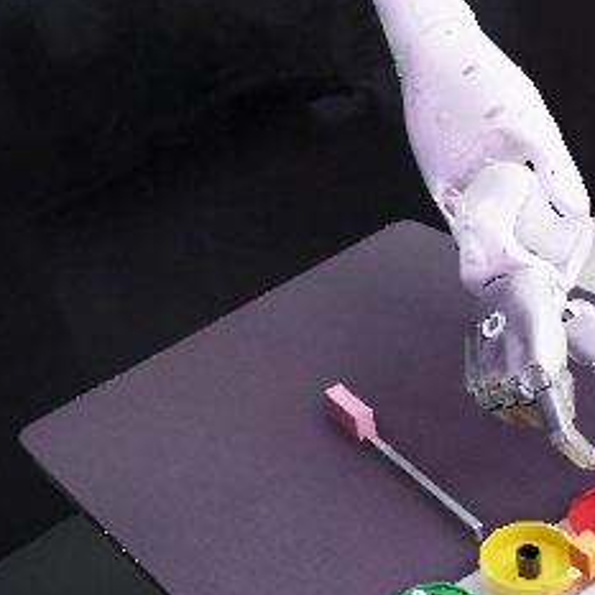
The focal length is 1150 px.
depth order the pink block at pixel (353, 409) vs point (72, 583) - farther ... Point (72, 583)
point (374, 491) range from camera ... 1.1 m
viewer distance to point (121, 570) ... 2.0 m
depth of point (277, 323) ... 1.3 m
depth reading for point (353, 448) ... 1.1 m
